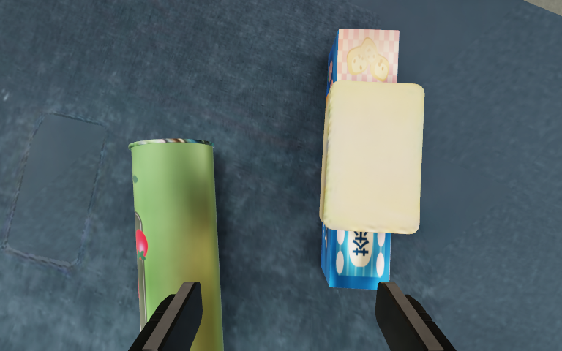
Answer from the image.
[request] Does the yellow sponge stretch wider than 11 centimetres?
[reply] no
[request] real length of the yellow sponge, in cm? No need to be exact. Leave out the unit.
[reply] 11
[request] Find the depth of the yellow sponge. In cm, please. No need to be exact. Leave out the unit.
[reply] 18
